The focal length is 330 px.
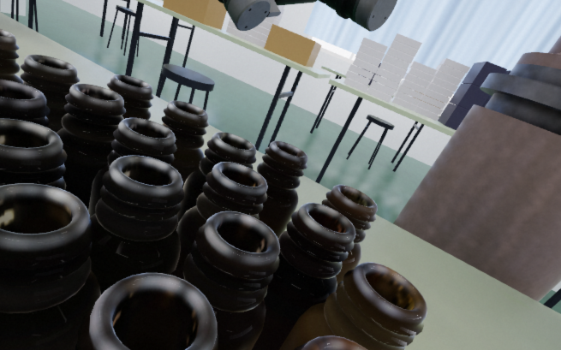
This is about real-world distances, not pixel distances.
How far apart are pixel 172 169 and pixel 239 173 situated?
22 millimetres

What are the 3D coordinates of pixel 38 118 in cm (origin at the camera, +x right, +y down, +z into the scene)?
(-6.0, -1.4, 7.7)

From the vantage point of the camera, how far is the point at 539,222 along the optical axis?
0.958ft

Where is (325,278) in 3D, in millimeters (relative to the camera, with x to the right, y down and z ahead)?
(11, 26, 80)

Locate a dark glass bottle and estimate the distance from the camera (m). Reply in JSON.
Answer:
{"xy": [143, 332], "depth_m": 0.045}

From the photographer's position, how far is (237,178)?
92 millimetres

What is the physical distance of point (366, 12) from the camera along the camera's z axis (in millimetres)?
595

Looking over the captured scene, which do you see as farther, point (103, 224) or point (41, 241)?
point (103, 224)

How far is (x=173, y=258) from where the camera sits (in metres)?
0.072

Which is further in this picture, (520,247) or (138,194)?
(520,247)

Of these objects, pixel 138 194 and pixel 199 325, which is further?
pixel 138 194

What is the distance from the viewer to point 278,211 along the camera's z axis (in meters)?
0.122

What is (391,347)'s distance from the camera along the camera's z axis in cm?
6.2

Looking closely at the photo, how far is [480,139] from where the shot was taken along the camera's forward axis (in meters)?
0.324

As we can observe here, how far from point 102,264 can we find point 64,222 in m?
0.017

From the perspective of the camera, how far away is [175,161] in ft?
0.385
